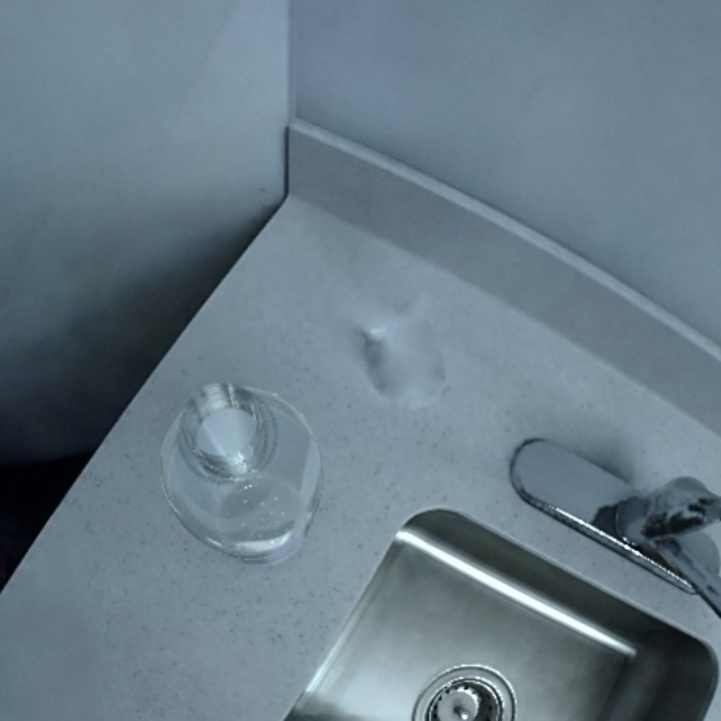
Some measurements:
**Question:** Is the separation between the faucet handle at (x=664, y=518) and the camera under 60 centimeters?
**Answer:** yep

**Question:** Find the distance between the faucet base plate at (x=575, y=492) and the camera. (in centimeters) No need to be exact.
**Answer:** 45 centimeters

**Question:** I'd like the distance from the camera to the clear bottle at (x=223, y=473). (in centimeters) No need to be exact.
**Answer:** 17 centimeters

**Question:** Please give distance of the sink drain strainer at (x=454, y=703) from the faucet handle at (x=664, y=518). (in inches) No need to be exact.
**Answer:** 13 inches

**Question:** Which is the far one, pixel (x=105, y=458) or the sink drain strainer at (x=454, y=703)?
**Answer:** the sink drain strainer at (x=454, y=703)

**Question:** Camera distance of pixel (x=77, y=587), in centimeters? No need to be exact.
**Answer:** 38 centimeters

